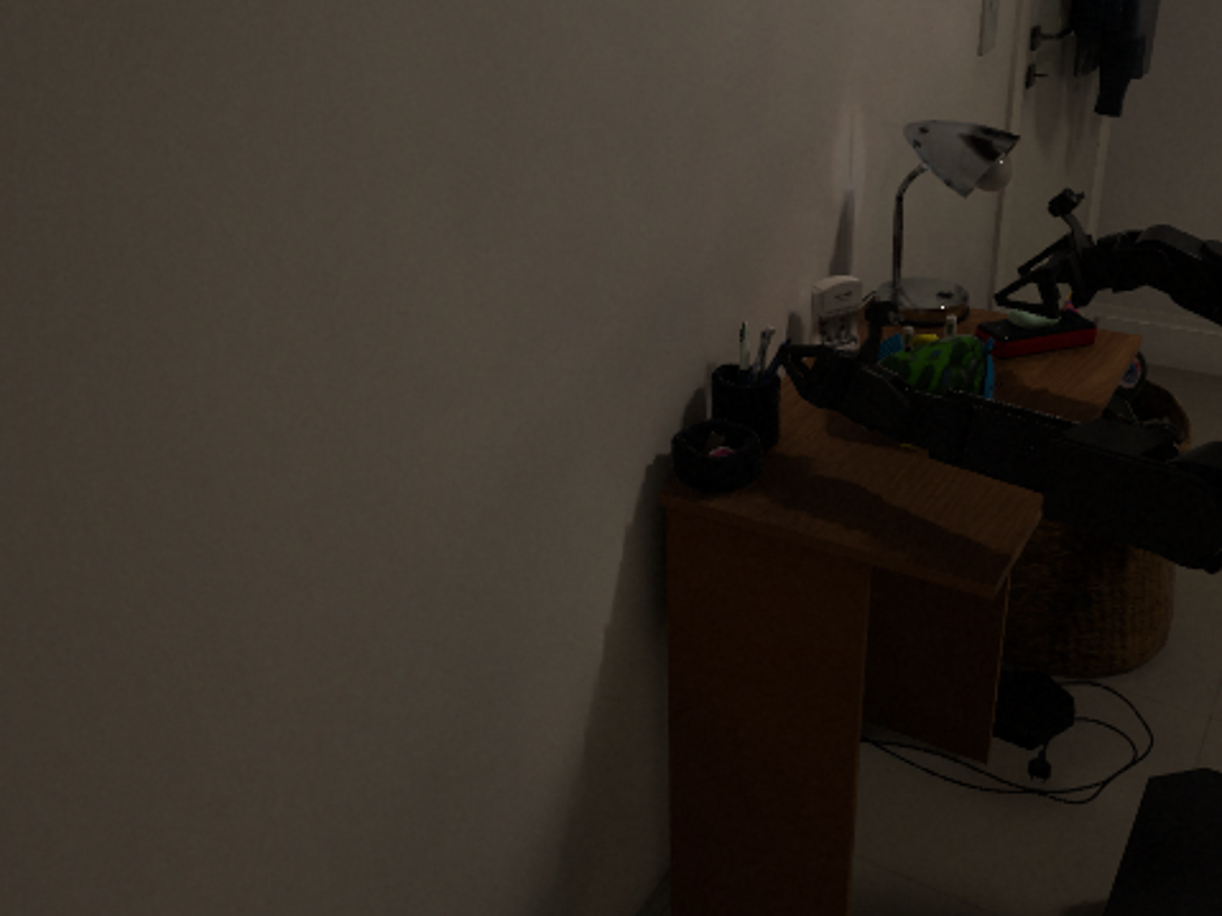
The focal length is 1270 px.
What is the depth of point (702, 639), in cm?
154.7
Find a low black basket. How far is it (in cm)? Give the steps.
Location: (692, 455)
Endpoints: (670, 456), (762, 456)
Apparent size = 762 − 670 = 92 px
Actual size ≈ 10.5 cm
Depth = focal length × actual size ÷ apparent size = 1270 × 10.5 ÷ 92 = 144.9 cm
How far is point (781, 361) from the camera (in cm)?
151.3
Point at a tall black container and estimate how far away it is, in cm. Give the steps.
Location: (766, 412)
Endpoints: (711, 406), (780, 406)
Apparent size = 780 − 711 = 69 px
Actual size ≈ 8.3 cm
Depth = focal length × actual size ÷ apparent size = 1270 × 8.3 ÷ 69 = 152.8 cm
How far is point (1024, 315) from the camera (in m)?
1.752
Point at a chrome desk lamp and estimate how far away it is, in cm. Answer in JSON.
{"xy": [988, 164], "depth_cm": 173.1}
